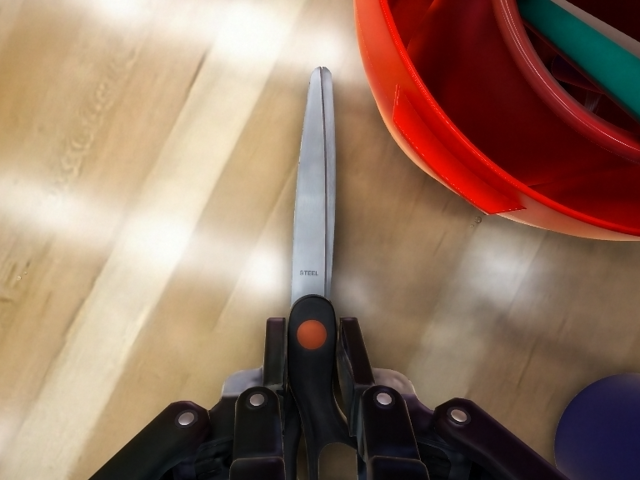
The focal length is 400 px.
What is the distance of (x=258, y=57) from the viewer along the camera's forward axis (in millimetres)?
162

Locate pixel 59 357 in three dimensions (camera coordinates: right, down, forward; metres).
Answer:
(-0.108, 0.049, 0.157)

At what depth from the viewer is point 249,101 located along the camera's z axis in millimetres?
162

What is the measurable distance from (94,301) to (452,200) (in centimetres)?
15.4

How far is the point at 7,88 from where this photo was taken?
15.4cm

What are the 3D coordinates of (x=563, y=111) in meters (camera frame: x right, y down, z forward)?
(0.048, -0.025, 0.082)

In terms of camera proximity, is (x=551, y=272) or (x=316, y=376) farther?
(x=551, y=272)

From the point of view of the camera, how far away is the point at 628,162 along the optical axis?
0.101 meters

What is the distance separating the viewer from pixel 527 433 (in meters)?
0.172

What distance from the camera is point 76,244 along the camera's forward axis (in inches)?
6.18

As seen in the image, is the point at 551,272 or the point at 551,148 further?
the point at 551,272

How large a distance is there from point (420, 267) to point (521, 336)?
0.051 metres

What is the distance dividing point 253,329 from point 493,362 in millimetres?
100

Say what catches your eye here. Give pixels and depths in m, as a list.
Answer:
- scissors (313, 195): 0.149 m

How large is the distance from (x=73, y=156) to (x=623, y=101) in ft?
0.587

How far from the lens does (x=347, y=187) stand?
0.165m

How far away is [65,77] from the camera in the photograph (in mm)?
156
